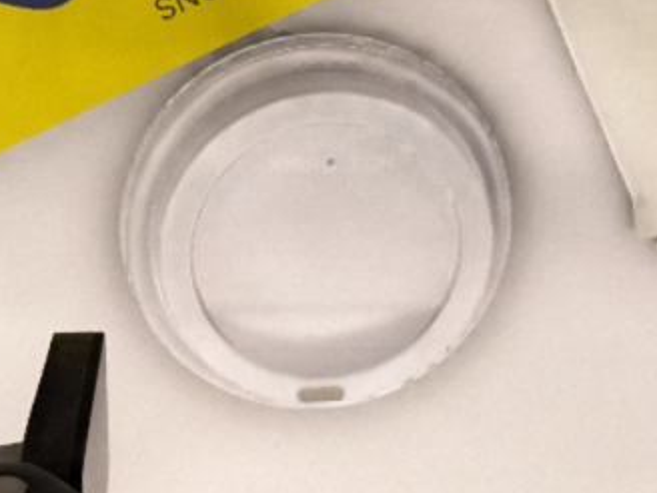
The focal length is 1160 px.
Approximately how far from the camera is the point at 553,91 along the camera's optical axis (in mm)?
270

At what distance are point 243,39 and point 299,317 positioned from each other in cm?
6.4

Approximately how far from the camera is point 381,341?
0.877 feet

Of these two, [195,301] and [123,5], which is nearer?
[123,5]

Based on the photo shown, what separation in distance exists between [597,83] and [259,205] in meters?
0.082

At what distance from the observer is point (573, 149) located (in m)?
0.276

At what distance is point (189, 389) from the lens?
287 mm

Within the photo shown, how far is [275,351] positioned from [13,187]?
7.2 centimetres

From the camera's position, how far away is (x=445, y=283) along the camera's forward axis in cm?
26.6

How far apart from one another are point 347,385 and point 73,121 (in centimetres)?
8.7

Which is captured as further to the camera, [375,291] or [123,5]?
[375,291]

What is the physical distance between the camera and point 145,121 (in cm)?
26.2

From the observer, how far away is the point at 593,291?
0.951ft

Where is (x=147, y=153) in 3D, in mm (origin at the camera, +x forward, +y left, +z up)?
(256, 40, 21)

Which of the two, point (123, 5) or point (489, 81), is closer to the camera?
point (123, 5)

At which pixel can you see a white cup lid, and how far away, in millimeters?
[247, 201], 252 millimeters

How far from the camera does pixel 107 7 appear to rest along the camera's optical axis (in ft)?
0.684

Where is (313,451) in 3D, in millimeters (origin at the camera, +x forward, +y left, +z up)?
(297, 4, -52)
